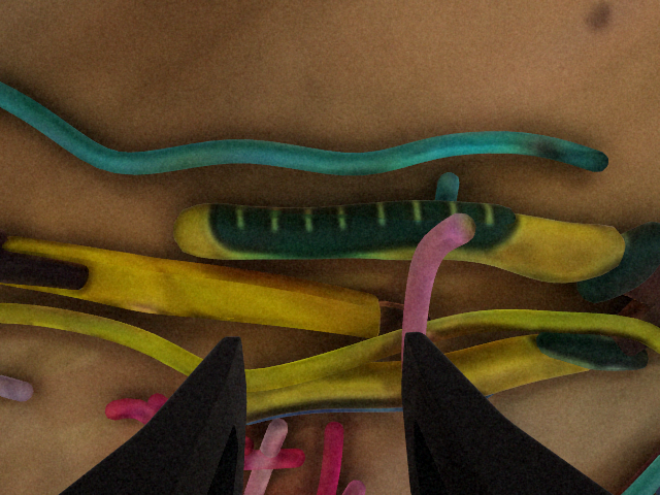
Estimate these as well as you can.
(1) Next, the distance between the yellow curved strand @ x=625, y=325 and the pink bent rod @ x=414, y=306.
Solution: 2.7 inches
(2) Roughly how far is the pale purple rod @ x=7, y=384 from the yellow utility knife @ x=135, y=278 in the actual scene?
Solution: 2.4 inches
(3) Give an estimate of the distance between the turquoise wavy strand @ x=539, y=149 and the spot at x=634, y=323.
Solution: 2.4 inches
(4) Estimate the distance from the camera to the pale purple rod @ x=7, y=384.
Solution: 8.7 inches
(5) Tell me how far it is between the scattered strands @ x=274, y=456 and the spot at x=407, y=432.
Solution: 4.9 inches
